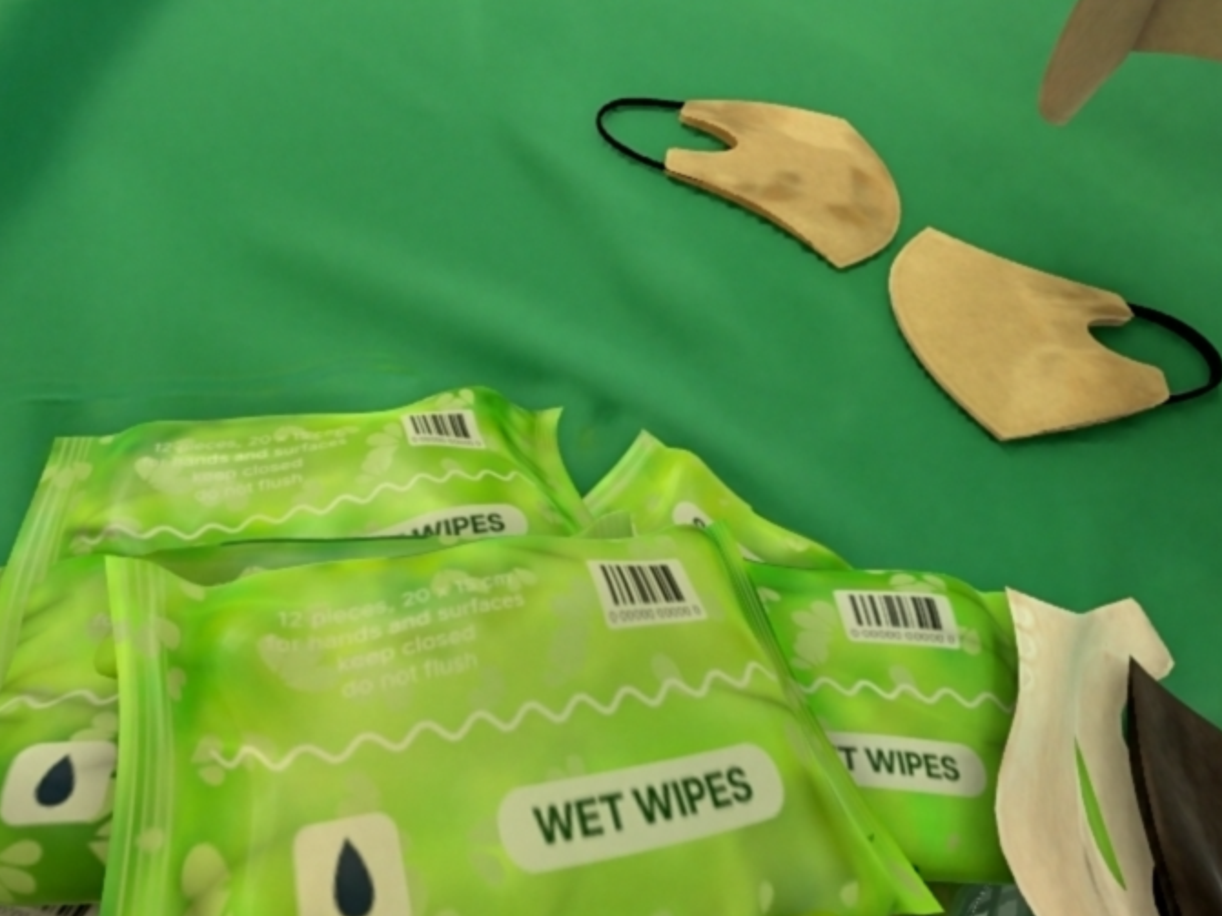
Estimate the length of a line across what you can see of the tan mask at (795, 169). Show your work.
True span ≈ 13.3 cm
Opposite edges: (665, 100), (898, 223)
Span in pixels = sqrt((898 - 665)^2 + (223 - 100)^2) = 263 px
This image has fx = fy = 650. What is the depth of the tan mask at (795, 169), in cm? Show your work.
Depth = focal length * true span / span in pixels = 650 * 13.3 / 263 = 32.9 cm
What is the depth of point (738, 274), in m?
0.281
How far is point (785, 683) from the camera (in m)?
0.149
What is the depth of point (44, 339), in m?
0.214
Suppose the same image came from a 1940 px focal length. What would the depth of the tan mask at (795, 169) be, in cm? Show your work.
Depth = focal length * true span / span in pixels = 1940 * 13.3 / 263 = 98.1 cm
